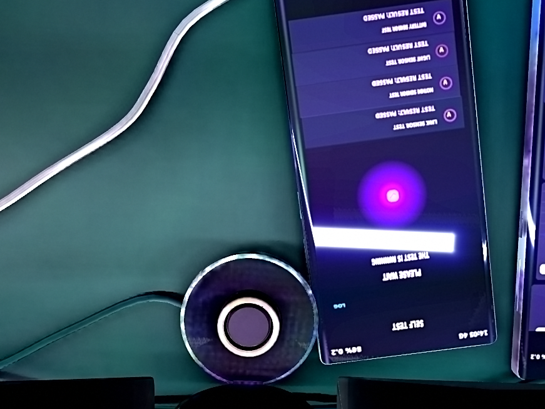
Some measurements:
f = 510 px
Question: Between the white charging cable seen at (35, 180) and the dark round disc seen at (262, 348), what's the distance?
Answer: 11.4 cm

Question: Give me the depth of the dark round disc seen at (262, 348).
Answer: 19.8 cm

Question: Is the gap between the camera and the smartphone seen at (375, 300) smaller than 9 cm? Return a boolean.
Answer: false

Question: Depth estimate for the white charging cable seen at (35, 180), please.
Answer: 20.8 cm

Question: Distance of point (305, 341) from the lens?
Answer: 20.4 cm

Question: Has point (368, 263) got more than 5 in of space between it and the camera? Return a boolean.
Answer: true

